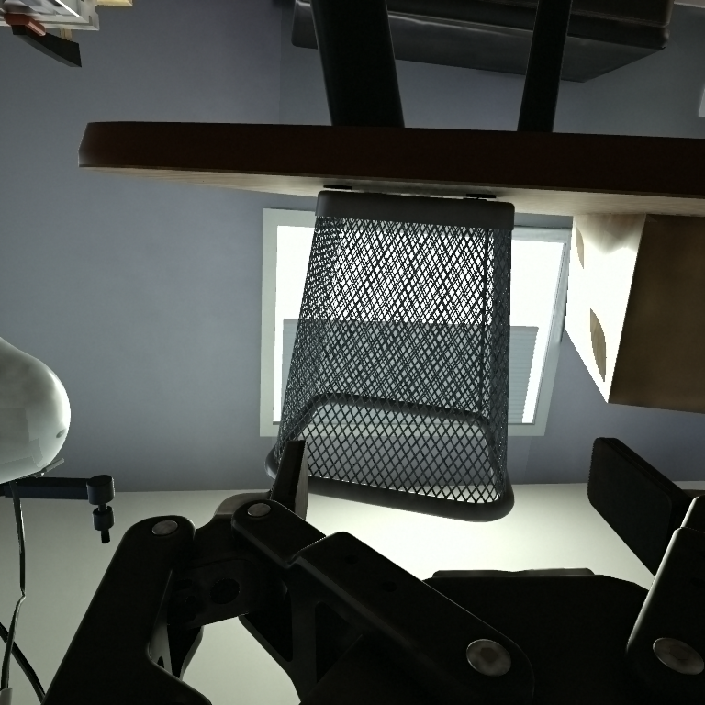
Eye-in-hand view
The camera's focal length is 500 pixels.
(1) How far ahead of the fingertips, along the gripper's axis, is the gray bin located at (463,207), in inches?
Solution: 0.7 in or so.
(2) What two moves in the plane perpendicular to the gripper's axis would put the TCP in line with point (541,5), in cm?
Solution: Go 13.6 cm to the right and 25.4 cm up.
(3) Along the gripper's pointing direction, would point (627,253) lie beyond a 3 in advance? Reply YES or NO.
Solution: YES
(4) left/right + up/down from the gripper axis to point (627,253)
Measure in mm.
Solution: To line the gripper up with point (627,253) in its own frame, it should move 127 mm to the right and 56 mm up.
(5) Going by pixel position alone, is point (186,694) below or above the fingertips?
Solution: In the camera image, point (186,694) is below the fingertips.
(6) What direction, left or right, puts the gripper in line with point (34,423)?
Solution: Left, that's it.
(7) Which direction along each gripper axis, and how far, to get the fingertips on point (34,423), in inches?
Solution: Using the gripper's own axes, the move from the fingertips to point (34,423) is 10.6 in to the left, 2.9 in down and 7.8 in forward.
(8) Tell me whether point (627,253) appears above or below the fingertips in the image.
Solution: In the image, point (627,253) is above the fingertips.
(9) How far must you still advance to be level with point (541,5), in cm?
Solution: About 33.9 cm along the axis.
